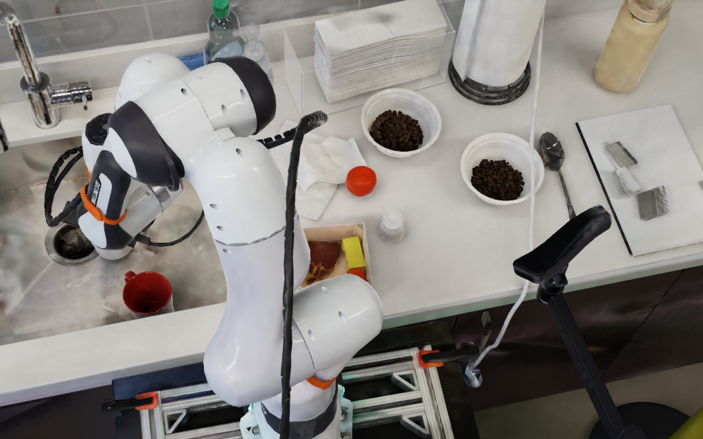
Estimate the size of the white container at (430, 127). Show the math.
Real size ≈ 15.2 cm
Opposite edges: (373, 94), (427, 148)
Size in the image = √((427 - 373)² + (148 - 94)²) = 76 px
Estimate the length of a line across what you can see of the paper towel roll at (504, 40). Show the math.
Real size ≈ 14.3 cm
Opposite edges: (458, 30), (531, 47)
Size in the image = √((531 - 458)² + (47 - 30)²) = 75 px
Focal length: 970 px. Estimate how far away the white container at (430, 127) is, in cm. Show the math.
Distance = focal length · real size / size in the image = 970 · 15.2 / 76 = 194.0 cm
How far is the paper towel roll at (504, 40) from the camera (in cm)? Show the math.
Distance = focal length · real size / size in the image = 970 · 14.3 / 75 = 184.9 cm
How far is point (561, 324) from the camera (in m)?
1.43
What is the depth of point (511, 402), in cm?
241.6
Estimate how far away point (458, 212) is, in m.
1.81
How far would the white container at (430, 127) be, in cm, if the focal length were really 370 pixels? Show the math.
Distance = focal length · real size / size in the image = 370 · 15.2 / 76 = 74.0 cm
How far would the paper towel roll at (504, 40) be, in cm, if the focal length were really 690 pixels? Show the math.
Distance = focal length · real size / size in the image = 690 · 14.3 / 75 = 131.6 cm
